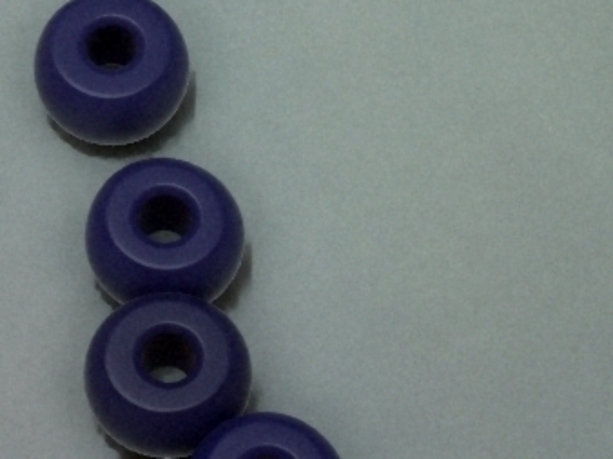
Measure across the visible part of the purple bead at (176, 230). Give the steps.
Physical span ≈ 3.0 cm
Endpoints: (85, 232), (244, 229)
Span in the image = sqrt((244 - 85)^2 + (232 - 229)^2) = 159 px
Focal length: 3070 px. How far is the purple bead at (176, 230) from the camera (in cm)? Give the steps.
Distance = focal length * physical span / span in the image = 3070 * 3.0 / 159 = 57.9 cm
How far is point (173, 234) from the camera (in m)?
0.596
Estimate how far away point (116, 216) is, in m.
0.576
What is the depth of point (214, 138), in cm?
60.6
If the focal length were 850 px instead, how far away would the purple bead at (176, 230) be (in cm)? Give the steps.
Distance = focal length * physical span / span in the image = 850 * 3.0 / 159 = 16.0 cm
